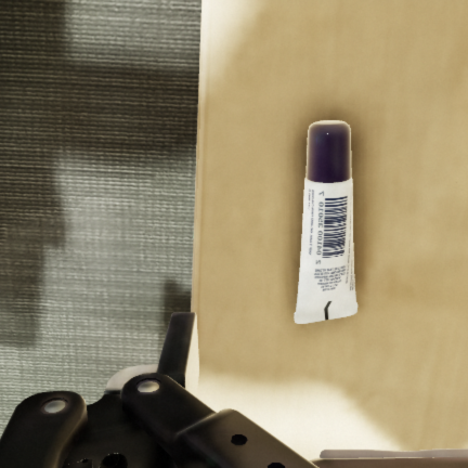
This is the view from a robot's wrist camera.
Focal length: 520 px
> Give me the fingertip distance to the white tube at (332, 250). I need it in inches. Return JSON.
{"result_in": 1.6}
> Give me the fingertip distance to the spot at pixel (434, 70). I need it in inches. Return JSON.
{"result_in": 4.1}
> Give me the fingertip distance to the spot at pixel (221, 348). I need it in inches. Return JSON.
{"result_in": 3.0}
> Give me the fingertip distance to the spot at pixel (374, 320). I need it in inches. Return JSON.
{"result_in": 2.6}
